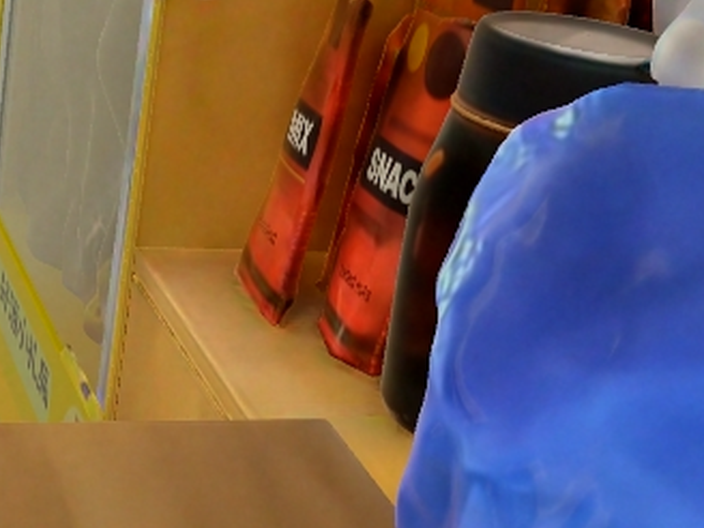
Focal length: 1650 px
The z-distance from the camera to the red packet at <288, 230> is 0.914 m.
Judging by eye, the point at <1, 406> is 1.441 m from the camera.
From the lens, the point at <529, 80> is about 0.737 m away.
